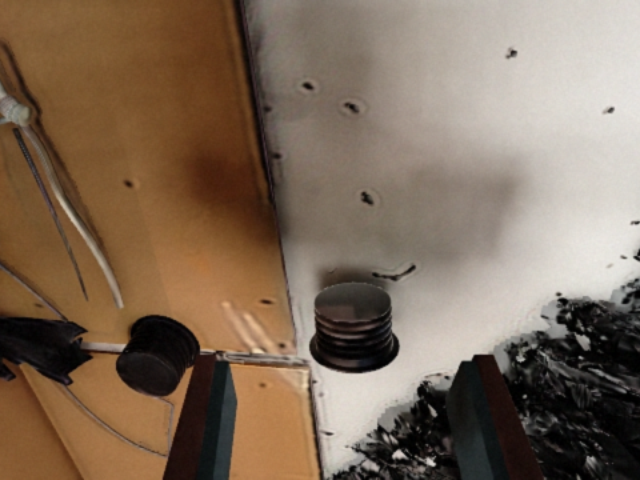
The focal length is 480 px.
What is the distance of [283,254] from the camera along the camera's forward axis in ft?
0.684

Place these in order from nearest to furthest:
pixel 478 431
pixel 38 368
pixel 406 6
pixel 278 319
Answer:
1. pixel 478 431
2. pixel 406 6
3. pixel 278 319
4. pixel 38 368

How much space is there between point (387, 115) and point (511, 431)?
0.368 feet

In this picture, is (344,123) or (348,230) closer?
(344,123)

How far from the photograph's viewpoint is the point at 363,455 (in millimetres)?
271

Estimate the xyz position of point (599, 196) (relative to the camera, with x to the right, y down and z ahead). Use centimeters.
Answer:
(10.0, -1.5, 17.3)

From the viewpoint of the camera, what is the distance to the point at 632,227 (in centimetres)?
17.7

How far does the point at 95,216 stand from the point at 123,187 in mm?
24

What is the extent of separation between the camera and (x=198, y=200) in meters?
0.197

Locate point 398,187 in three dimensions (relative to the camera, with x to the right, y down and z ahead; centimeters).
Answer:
(3.0, -2.0, 18.4)

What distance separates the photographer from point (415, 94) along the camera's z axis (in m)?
0.165

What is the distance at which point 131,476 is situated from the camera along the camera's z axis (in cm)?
32.8

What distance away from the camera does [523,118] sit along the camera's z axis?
0.536 feet

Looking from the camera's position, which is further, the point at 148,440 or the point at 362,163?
the point at 148,440

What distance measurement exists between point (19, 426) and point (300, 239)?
225 millimetres

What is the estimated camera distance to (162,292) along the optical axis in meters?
0.229

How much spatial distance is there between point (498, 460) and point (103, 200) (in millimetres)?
182

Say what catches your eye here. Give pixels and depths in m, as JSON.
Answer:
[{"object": "black ribbed cylinder", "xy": [362, 346], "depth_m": 0.186}, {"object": "thin whitish strands", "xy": [8, 106], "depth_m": 0.181}]
